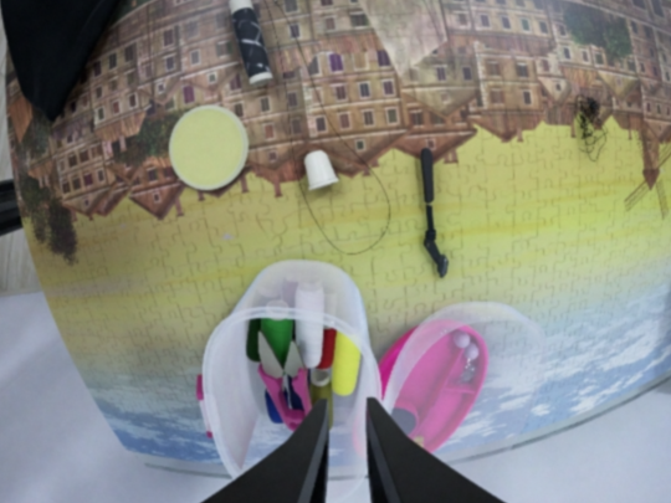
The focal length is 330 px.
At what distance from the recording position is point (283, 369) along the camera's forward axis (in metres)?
0.168

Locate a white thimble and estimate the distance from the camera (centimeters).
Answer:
[324, 170], 15.5 centimeters

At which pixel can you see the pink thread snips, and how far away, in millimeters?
[273, 386], 172 millimeters

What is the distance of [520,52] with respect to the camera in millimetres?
143

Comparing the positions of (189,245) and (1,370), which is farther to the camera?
(1,370)

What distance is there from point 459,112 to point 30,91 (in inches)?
11.15

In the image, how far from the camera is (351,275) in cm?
18.5

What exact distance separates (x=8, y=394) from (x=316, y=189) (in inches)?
28.24

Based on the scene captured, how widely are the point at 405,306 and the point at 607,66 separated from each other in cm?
21.5

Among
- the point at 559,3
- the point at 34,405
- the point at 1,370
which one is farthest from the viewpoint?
the point at 1,370

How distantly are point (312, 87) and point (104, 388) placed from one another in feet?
0.968

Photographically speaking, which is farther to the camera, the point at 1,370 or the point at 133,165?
the point at 1,370

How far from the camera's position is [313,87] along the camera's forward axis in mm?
155

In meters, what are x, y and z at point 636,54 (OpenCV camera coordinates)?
(0.219, -0.142, 0.132)

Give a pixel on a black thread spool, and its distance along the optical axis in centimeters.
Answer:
[259, 61], 13.9 centimeters

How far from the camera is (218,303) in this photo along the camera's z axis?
7.60 inches

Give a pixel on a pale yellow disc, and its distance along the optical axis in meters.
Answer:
[214, 134], 0.158 meters

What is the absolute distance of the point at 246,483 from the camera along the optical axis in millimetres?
49

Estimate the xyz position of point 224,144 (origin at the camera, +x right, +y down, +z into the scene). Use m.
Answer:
(-0.059, -0.057, 0.160)

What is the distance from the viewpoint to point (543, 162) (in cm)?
16.2

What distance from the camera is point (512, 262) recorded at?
0.594 ft
